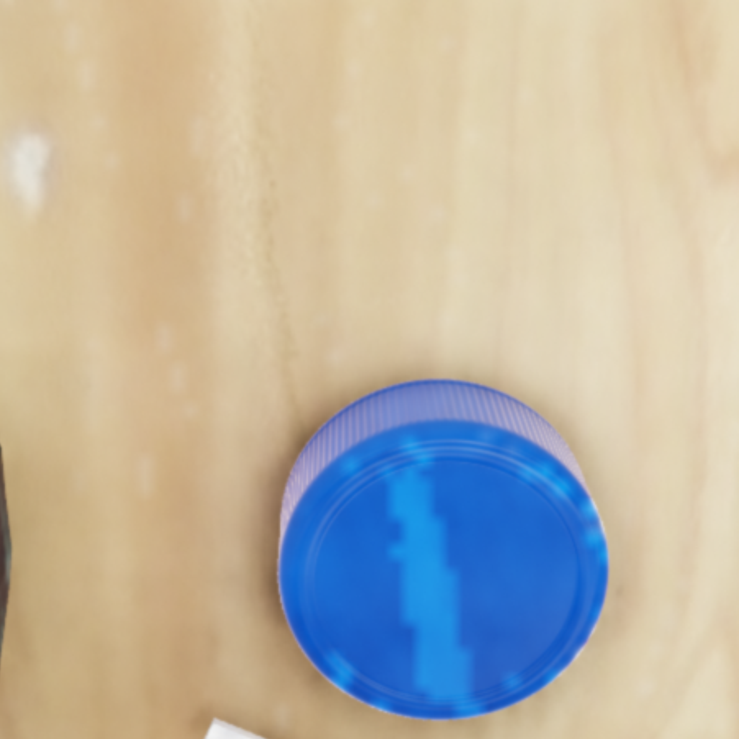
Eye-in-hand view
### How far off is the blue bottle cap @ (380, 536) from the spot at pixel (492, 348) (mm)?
21

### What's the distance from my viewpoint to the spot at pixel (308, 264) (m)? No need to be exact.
0.10

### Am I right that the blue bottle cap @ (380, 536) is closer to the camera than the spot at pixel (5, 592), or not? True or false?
false

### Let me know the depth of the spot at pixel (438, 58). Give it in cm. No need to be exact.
10

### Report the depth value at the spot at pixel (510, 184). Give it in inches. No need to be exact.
4

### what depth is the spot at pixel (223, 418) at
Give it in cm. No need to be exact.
11

